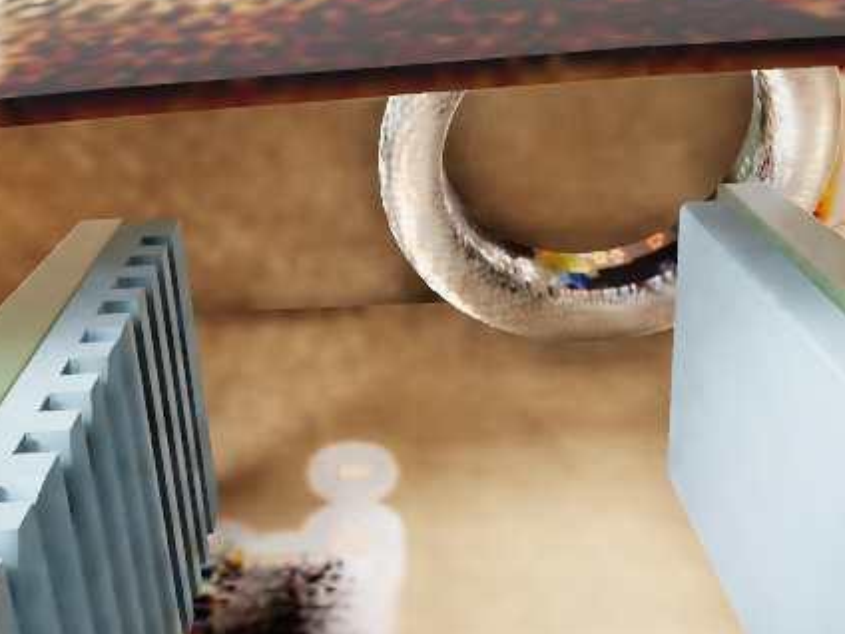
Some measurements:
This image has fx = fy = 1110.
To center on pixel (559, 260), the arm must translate right.
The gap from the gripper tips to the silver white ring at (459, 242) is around 1.8 centimeters.
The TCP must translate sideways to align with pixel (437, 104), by 0.1 centimeters right.
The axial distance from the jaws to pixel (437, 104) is 1.2 centimeters.
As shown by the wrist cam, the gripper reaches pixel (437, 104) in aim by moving up.
